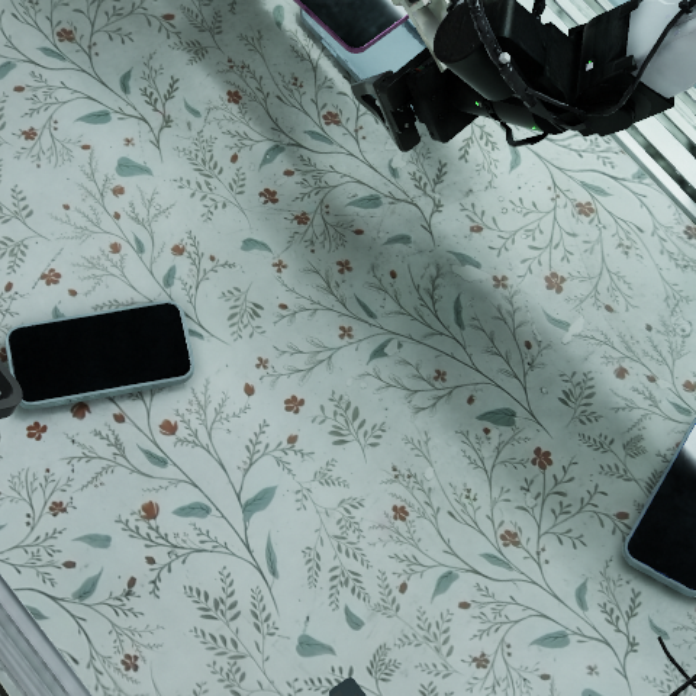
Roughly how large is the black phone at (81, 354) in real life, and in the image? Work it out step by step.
Real size ≈ 14.6 cm
Endpoints: (11, 367), (185, 337)
Apparent size = sqrt((185 - 11)^2 + (367 - 337)^2) = 177 px
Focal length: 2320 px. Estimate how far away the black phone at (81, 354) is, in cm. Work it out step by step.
Distance = focal length * real size / apparent size = 2320 * 14.6 / 177 = 191.4 cm
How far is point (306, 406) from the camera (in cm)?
191.8
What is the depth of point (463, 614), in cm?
183.9
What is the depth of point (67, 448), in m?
1.90
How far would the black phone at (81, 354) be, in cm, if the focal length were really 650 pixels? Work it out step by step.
Distance = focal length * real size / apparent size = 650 * 14.6 / 177 = 53.6 cm
